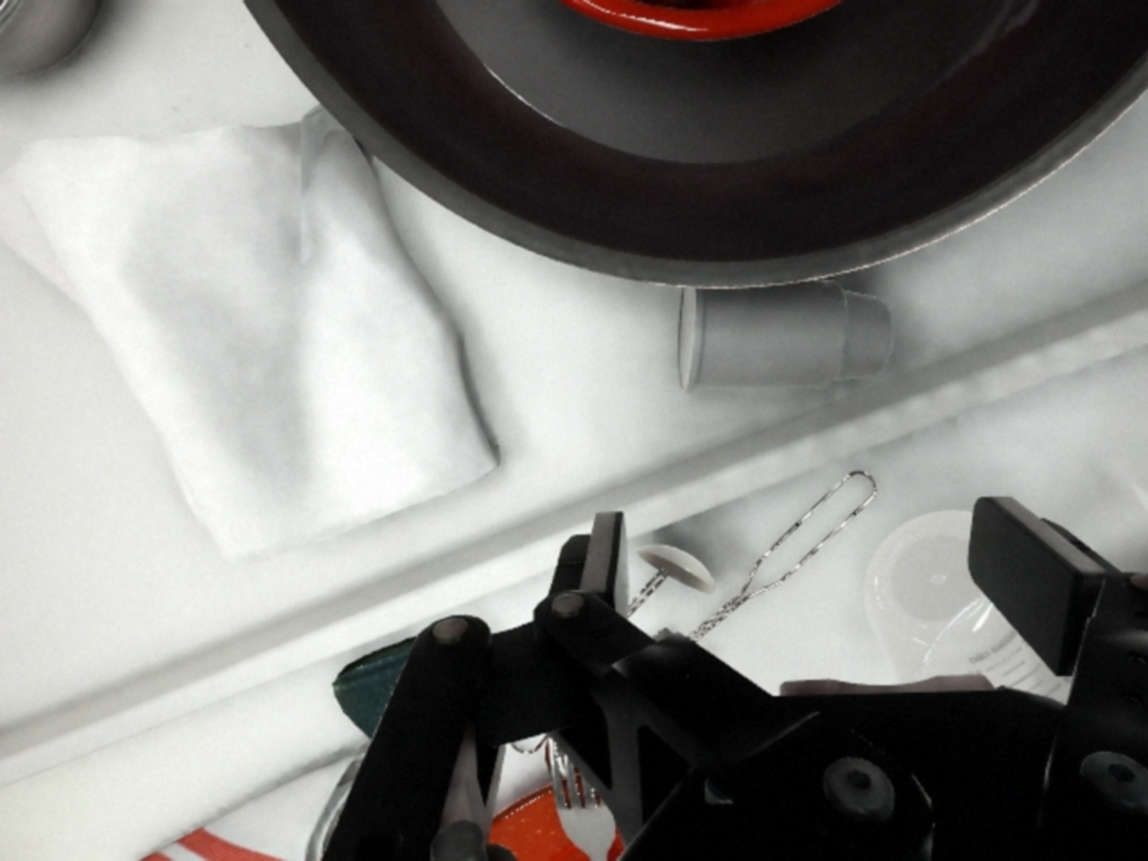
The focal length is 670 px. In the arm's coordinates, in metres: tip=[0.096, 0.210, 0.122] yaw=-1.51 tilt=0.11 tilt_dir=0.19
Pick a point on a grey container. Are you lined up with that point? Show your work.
Grey container: pixel (718, 329)
Spot straight below the gripper: (741, 433)
Error right in the picture ≈ -0.010 m
Error up in the picture ≈ 0.045 m
Picture right, in the arm's axes = (cos(yaw), sin(yaw)) = (cos(-1.51), sin(-1.51)) = (0.061, -0.998)
Picture up, in the arm's axes = (-sin(yaw), cos(yaw)) = (0.998, 0.061)
Move = error right × picture right + error up × picture up = -0.010 × (0.061, -0.998) + 0.045 × (0.998, 0.061) = (0.044, 0.013) m
Target = tip + move = (0.096, 0.210) + (0.044, 0.013) = (0.140, 0.223) m
Length of the move = √(0.044² + 0.013²) = 0.046 m
Lined up (within 0.02 m)? 0.046 ≥ 0.02, so no
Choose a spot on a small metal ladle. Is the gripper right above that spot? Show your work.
Small metal ladle: pixel (678, 562)
Spot straight below the gripper: (741, 433)
Error right in the picture ≈ -0.027 m
Error up in the picture ≈ -0.043 m
Picture right, in the arm's axes = (cos(yaw), sin(yaw)) = (cos(-1.51), sin(-1.51)) = (0.061, -0.998)
Picture up, in the arm's axes = (-sin(yaw), cos(yaw)) = (0.998, 0.061)
Move = error right × picture right + error up × picture up = -0.027 × (0.061, -0.998) + (-0.043) × (0.998, 0.061) = (-0.045, 0.024) m
Target = tip + move = (0.096, 0.210) + (-0.045, 0.024) = (0.051, 0.234) m
Length of the move = √((-0.045)² + 0.024²) = 0.051 m
Lined up (within 0.02 m)? 0.051 ≥ 0.02, so no
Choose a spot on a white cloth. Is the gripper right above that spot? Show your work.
White cloth: pixel (320, 422)
Spot straight below the gripper: (741, 433)
Error right in the picture ≈ -0.152 m
Error up in the picture ≈ 0.017 m
Picture right, in the arm's axes = (cos(yaw), sin(yaw)) = (cos(-1.51), sin(-1.51)) = (0.061, -0.998)
Picture up, in the arm's axes = (-sin(yaw), cos(yaw)) = (0.998, 0.061)
Move = error right × picture right + error up × picture up = -0.152 × (0.061, -0.998) + 0.017 × (0.998, 0.061) = (0.008, 0.153) m
Target = tip + move = (0.096, 0.210) + (0.008, 0.153) = (0.104, 0.363) m
Length of the move = √(0.008² + 0.153²) = 0.153 m
Lined up (within 0.02 m)? 0.153 ≥ 0.02, so no
